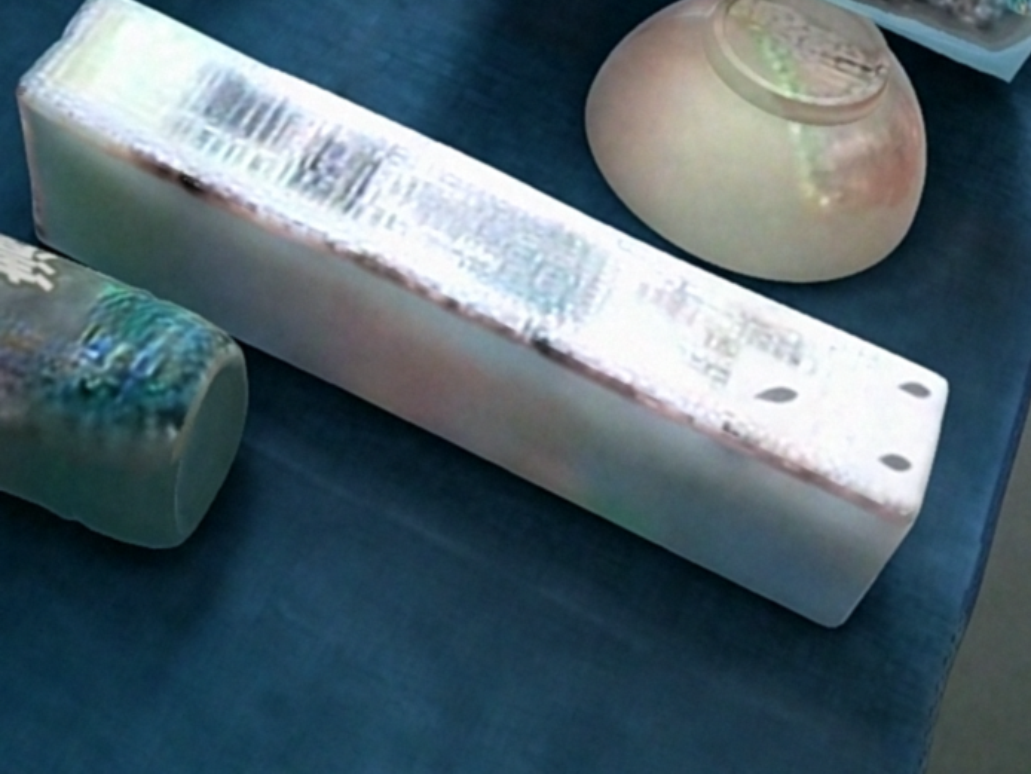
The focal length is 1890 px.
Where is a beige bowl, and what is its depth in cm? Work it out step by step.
Position in the image: (792, 137)
Edges: (603, 64), (920, 192)
Span in the image = sqrt((920 - 603)**2 + (192 - 64)**2) = 342 px
Physical span ~ 11.4 cm
Depth = focal length * physical span / span in the image = 1890 * 11.4 / 342 = 63.0 cm
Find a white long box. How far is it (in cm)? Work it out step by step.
Position in the image: (739, 470)
Edges: (19, 80), (916, 517)
Span in the image = sqrt((916 - 19)**2 + (517 - 80)**2) = 998 px
Physical span ~ 26.9 cm
Depth = focal length * physical span / span in the image = 1890 * 26.9 / 998 = 50.9 cm
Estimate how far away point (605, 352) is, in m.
0.498
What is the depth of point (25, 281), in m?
0.500
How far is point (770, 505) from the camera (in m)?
0.505
